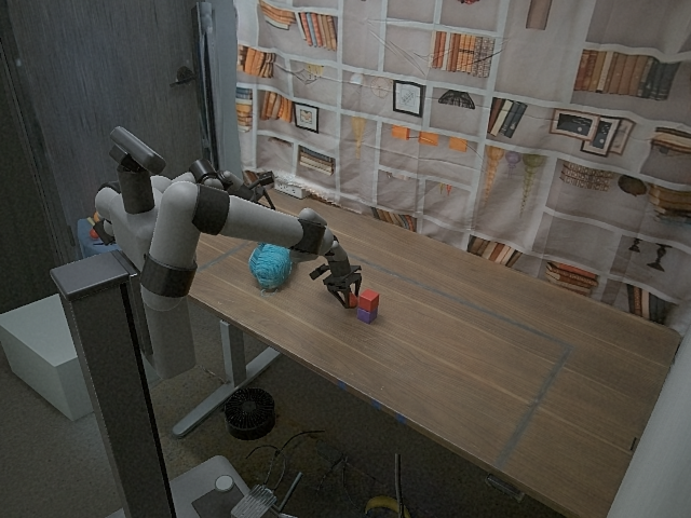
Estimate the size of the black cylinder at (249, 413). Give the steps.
True size ≈ 21.6 cm
Edges: (247, 388), (252, 440)
Size in the image = √((252 − 247)² + (440 − 388)²) = 52 px
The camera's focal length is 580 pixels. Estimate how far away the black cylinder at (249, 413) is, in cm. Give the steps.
Distance from the camera = focal length × true size ÷ size in the image = 580 × 21.6 ÷ 52 = 240.9 cm
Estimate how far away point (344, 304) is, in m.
1.63
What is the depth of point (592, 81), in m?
1.51
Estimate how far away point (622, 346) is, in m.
1.56
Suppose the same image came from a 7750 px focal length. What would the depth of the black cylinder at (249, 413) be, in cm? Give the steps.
Distance from the camera = focal length × true size ÷ size in the image = 7750 × 21.6 ÷ 52 = 3219.2 cm
